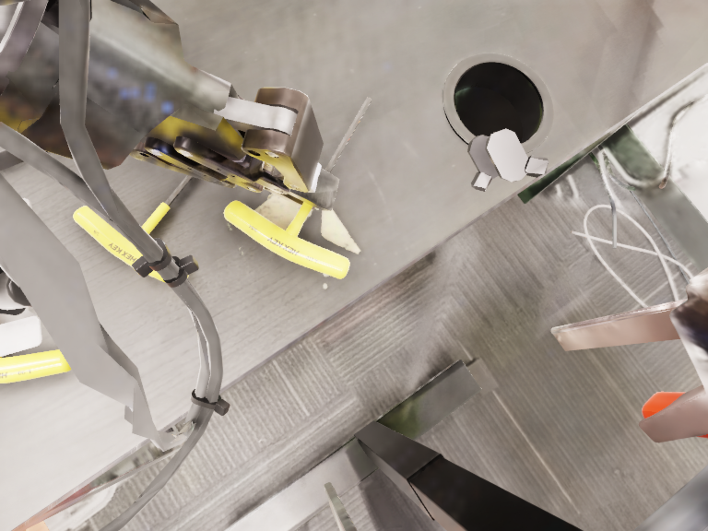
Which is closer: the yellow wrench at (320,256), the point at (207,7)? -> the yellow wrench at (320,256)
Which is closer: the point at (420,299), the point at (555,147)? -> the point at (555,147)
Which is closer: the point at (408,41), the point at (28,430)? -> the point at (28,430)
